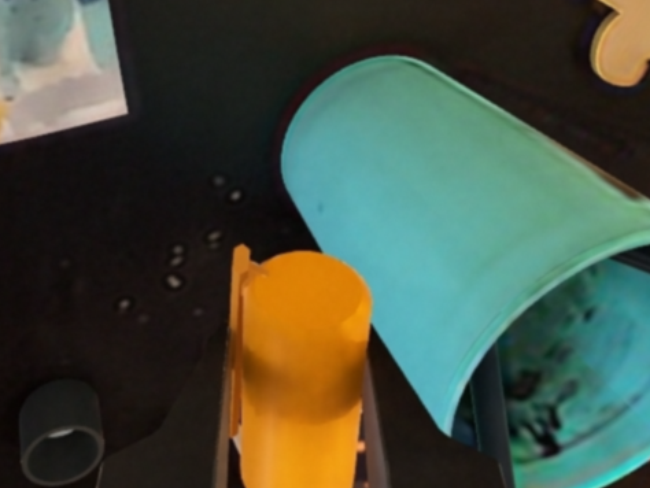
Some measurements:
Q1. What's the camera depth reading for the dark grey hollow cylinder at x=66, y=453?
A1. It's 29.3 centimeters away.

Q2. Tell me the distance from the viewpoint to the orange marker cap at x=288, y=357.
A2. I'd say 12.3 centimeters.

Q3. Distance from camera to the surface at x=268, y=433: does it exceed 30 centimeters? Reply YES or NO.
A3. NO

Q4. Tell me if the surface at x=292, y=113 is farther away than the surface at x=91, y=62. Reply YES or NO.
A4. YES

